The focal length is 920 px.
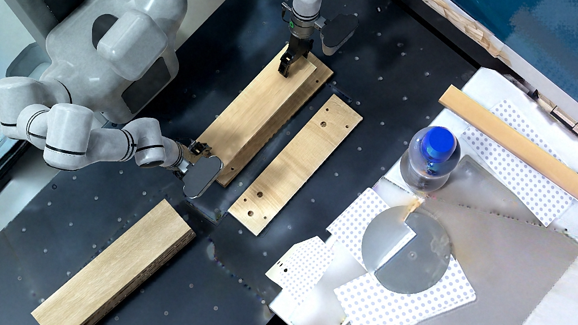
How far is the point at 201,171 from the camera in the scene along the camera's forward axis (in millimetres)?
1826

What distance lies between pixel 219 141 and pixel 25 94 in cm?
49.2

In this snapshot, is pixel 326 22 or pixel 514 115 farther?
pixel 514 115

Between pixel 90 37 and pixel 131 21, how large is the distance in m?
0.16

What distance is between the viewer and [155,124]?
67.53 inches

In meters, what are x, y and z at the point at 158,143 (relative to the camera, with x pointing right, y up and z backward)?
(-0.243, 0.035, -1.708)

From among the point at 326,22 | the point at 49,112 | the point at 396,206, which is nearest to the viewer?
the point at 49,112

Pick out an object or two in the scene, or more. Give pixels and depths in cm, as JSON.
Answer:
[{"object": "tan wood strip", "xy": [541, 159], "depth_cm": 202.5}, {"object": "white dot sheet", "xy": [515, 176], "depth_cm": 203.0}, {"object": "grey round disc", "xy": [410, 253], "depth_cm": 199.2}, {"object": "plain light wood panel", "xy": [110, 280], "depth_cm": 198.7}, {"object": "drilled light wood panel", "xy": [337, 128], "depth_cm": 216.3}]

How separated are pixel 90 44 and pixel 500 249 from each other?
3.177 ft

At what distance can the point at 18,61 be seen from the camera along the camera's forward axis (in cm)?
306.9

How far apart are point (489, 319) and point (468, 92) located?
19.96 inches

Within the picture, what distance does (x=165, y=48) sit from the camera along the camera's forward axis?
1.77 meters

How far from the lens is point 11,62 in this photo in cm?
303.2

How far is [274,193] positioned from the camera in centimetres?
212.8

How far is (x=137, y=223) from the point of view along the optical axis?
6.612 feet

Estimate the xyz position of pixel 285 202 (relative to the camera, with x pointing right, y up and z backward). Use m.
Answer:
(-0.007, -0.093, -2.123)

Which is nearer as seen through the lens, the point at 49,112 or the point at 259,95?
the point at 49,112

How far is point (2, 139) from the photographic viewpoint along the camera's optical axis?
2978 mm
